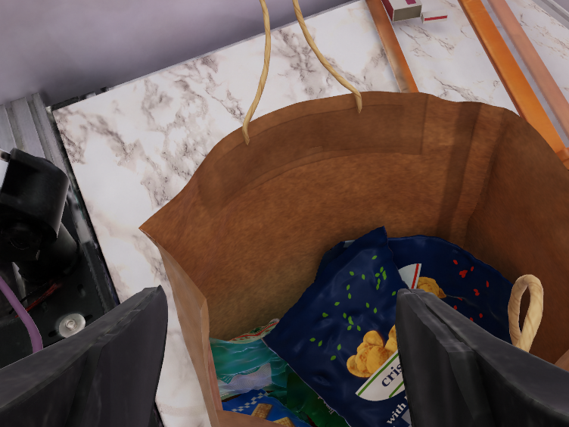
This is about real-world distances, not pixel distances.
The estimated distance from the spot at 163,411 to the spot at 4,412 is 0.52 m.
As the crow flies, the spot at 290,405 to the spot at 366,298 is 0.14 m.
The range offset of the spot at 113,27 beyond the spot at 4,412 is 0.73 m.
